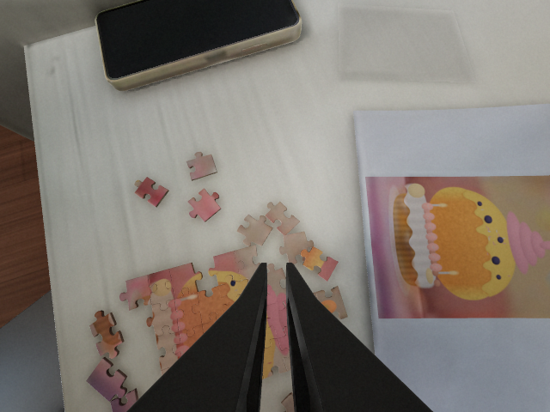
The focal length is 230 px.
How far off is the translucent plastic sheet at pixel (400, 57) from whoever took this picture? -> 19 cm.
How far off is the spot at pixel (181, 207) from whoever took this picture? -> 17 cm.
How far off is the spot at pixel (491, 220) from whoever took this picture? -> 16 cm.
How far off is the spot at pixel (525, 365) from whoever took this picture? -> 14 cm.
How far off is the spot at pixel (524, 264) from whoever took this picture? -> 15 cm.
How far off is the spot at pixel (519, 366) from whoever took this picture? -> 14 cm.
